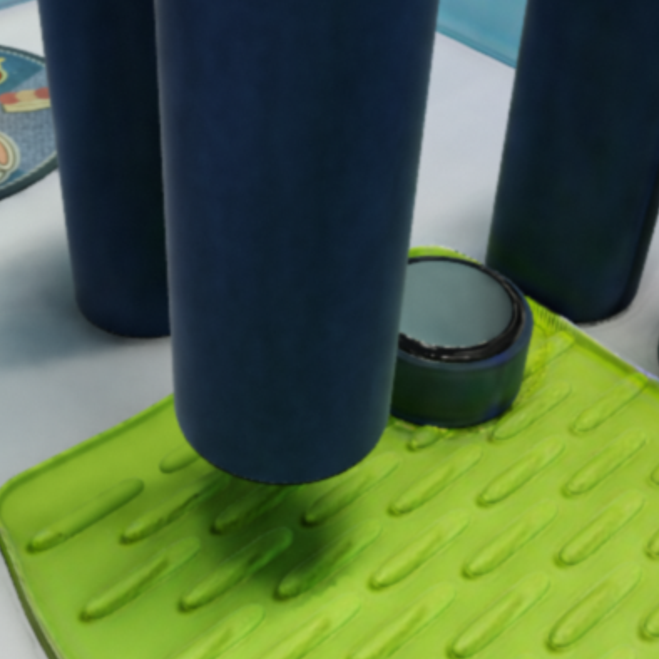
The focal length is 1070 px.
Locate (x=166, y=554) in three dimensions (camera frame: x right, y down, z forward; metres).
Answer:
(-0.051, 0.070, 0.340)

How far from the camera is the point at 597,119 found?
0.379 meters

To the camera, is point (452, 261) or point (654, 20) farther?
point (452, 261)

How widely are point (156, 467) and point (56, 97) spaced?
0.133 metres

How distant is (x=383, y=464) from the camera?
0.374m

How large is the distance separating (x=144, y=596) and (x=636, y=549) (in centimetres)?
15.6

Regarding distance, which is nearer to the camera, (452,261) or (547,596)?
(547,596)

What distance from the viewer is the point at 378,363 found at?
283 mm

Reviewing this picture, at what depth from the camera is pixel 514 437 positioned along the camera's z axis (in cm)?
39.2

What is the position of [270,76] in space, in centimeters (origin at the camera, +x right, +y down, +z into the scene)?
(-1.2, -5.1, 21.3)

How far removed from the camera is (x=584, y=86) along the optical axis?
37.3 centimetres

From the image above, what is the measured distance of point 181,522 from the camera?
1.166 feet

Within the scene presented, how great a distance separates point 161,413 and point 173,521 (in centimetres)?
4.8

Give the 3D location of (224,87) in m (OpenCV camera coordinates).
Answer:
(-0.022, -0.050, 0.218)

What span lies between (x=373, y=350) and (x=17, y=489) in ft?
0.497

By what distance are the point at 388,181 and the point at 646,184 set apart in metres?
0.192

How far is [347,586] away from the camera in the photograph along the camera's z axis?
1.120 feet

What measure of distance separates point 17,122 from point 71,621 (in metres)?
0.298

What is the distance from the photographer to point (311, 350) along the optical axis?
264 millimetres

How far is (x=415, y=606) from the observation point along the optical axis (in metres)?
0.333
